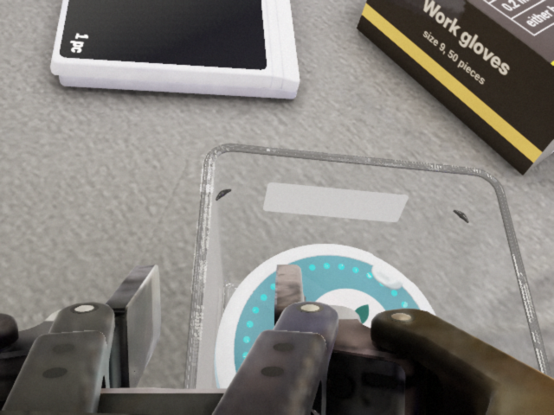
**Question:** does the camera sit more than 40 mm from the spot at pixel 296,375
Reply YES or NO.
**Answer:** YES

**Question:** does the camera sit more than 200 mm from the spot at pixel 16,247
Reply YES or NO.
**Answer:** YES

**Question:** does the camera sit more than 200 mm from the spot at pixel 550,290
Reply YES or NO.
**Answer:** YES

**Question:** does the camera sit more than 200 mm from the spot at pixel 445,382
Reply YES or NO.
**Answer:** NO

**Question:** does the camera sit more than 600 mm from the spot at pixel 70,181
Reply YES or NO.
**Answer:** NO

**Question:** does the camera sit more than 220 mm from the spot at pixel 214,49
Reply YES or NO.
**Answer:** YES

